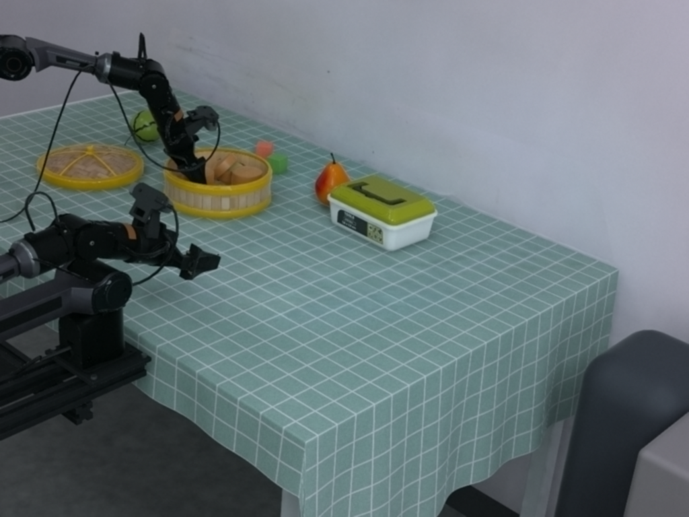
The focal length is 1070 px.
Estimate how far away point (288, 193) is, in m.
2.25
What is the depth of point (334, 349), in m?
1.70
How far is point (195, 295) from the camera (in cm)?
182.3
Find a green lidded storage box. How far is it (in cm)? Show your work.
Position in the image: (391, 219)
Opposite edges: (331, 190), (429, 233)
Size in the image = √((429 - 331)² + (233 - 190)²) = 107 px
True size ≈ 20.8 cm
Distance from the camera = focal length · true size / size in the image = 1070 · 20.8 / 107 = 208.0 cm
